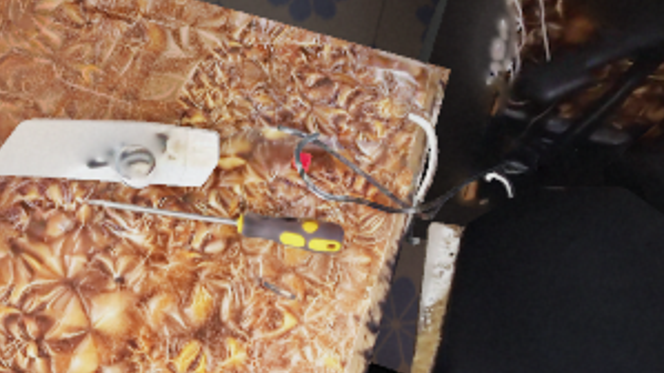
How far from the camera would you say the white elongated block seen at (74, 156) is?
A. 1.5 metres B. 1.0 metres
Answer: B
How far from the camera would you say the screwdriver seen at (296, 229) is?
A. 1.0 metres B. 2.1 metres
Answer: A
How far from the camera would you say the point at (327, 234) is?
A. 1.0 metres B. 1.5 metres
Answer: A
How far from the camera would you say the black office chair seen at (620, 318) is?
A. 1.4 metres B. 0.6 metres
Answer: A
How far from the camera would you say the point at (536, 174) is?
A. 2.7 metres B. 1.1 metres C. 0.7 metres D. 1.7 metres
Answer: D
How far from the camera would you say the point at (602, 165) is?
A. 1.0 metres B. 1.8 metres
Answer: B
